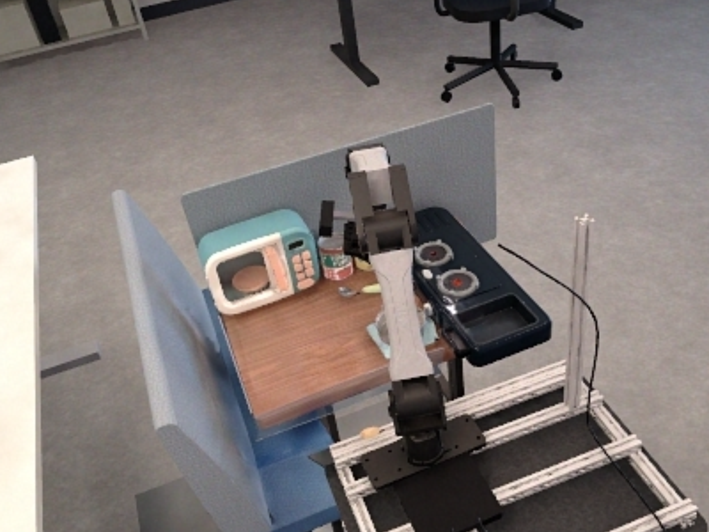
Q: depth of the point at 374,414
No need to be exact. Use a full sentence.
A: The camera sees the point at 374,414 at a depth of 7 feet.
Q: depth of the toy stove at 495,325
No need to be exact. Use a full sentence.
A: The camera sees the toy stove at 495,325 at a depth of 5 feet.
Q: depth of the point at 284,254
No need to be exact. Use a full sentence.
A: The camera sees the point at 284,254 at a depth of 5 feet.
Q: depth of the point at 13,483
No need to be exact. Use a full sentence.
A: The camera sees the point at 13,483 at a depth of 4 feet.
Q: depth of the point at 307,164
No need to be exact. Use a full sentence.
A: The camera sees the point at 307,164 at a depth of 5 feet.
